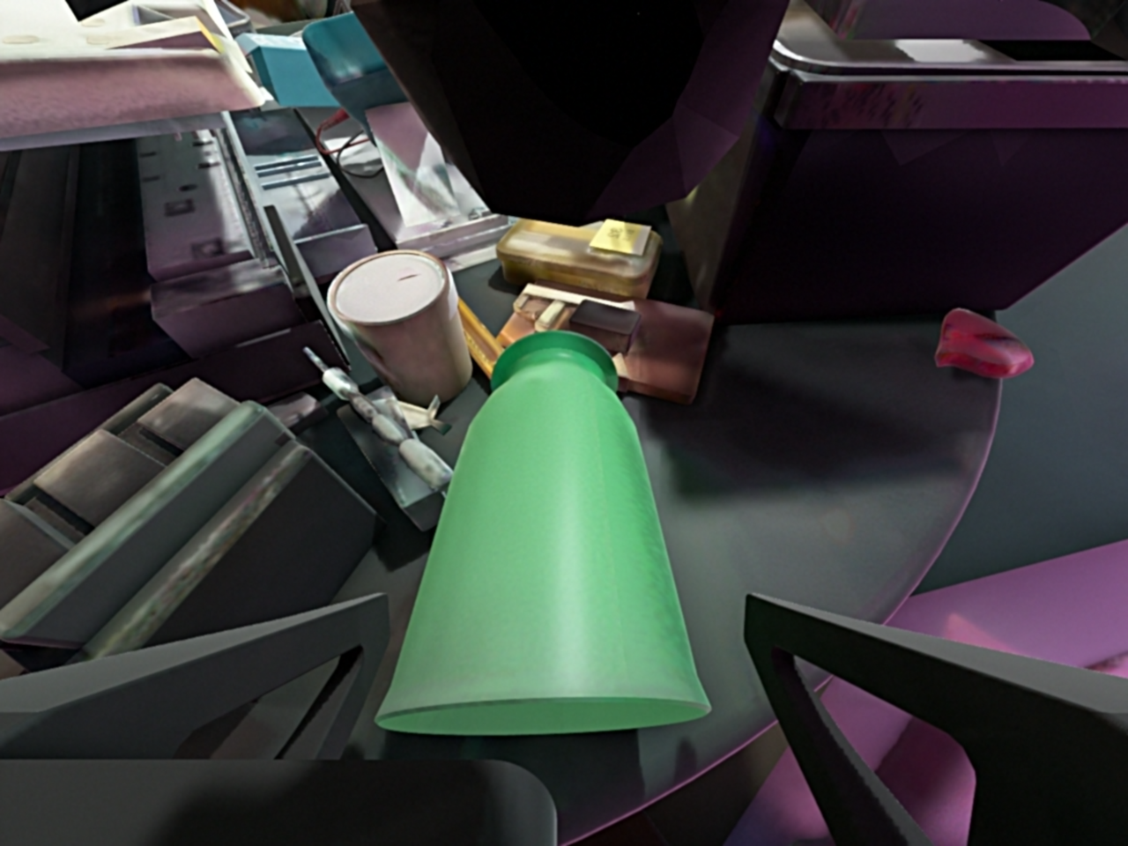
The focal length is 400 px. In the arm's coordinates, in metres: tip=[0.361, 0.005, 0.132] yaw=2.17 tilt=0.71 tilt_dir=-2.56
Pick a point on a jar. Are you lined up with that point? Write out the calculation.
Jar: pixel (422, 371)
Where the gripper would land if lowered straight down: (564, 633)
Error right in the picture ≈ -0.070 m
Error up in the picture ≈ 0.112 m
Picture right, in the arm's axes = (cos(yaw), sin(yaw)) = (cos(2.17), sin(2.17)) = (-0.564, 0.826)
Picture up, in the arm's axes = (-sin(yaw), cos(yaw)) = (-0.826, -0.564)
Move = error right × picture right + error up × picture up = -0.070 × (-0.564, 0.826) + 0.112 × (-0.826, -0.564) = (-0.053, -0.121) m
Target = tip + move = (0.361, 0.005) + (-0.053, -0.121) = (0.308, -0.116) m
Distance to move = √((-0.053)² + (-0.121)²) = 0.132 m
Lined up (within 0.02 m)? 0.132 ≥ 0.02, so no
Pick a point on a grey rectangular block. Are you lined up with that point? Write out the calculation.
Grey rectangular block: pixel (418, 508)
Where the gripper would land if lowered straight down: (564, 633)
Error right in the picture ≈ -0.058 m
Error up in the picture ≈ 0.042 m
Picture right, in the arm's axes = (cos(yaw), sin(yaw)) = (cos(2.17), sin(2.17)) = (-0.564, 0.826)
Picture up, in the arm's axes = (-sin(yaw), cos(yaw)) = (-0.826, -0.564)
Move = error right × picture right + error up × picture up = -0.058 × (-0.564, 0.826) + 0.042 × (-0.826, -0.564) = (-0.002, -0.072) m
Target = tip + move = (0.361, 0.005) + (-0.002, -0.072) = (0.359, -0.067) m
Distance to move = √((-0.002)² + (-0.072)²) = 0.072 m
Lined up (within 0.02 m)? 0.072 ≥ 0.02, so no
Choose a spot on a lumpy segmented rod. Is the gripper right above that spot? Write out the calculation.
Lumpy segmented rod: pixel (436, 467)
Where the gripper would land if lowered straight down: (564, 633)
Error right in the picture ≈ -0.052 m
Error up in the picture ≈ 0.056 m
Picture right, in the arm's axes = (cos(yaw), sin(yaw)) = (cos(2.17), sin(2.17)) = (-0.564, 0.826)
Picture up, in the arm's axes = (-sin(yaw), cos(yaw)) = (-0.826, -0.564)
Move = error right × picture right + error up × picture up = -0.052 × (-0.564, 0.826) + 0.056 × (-0.826, -0.564) = (-0.017, -0.075) m
Target = tip + move = (0.361, 0.005) + (-0.017, -0.075) = (0.344, -0.070) m
Distance to move = √((-0.017)² + (-0.075)²) = 0.077 m
Lined up (within 0.02 m)? 0.077 ≥ 0.02, so no
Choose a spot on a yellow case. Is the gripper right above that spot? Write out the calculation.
Yellow case: pixel (624, 255)
Where the gripper would land if lowered straight down: (564, 633)
Error right in the picture ≈ 0.038 m
Error up in the picture ≈ 0.219 m
Picture right, in the arm's axes = (cos(yaw), sin(yaw)) = (cos(2.17), sin(2.17)) = (-0.564, 0.826)
Picture up, in the arm's axes = (-sin(yaw), cos(yaw)) = (-0.826, -0.564)
Move = error right × picture right + error up × picture up = 0.038 × (-0.564, 0.826) + 0.219 × (-0.826, -0.564) = (-0.202, -0.092) m
Target = tip + move = (0.361, 0.005) + (-0.202, -0.092) = (0.159, -0.087) m
Distance to move = √((-0.202)² + (-0.092)²) = 0.222 m
Lined up (within 0.02 m)? 0.222 ≥ 0.02, so no
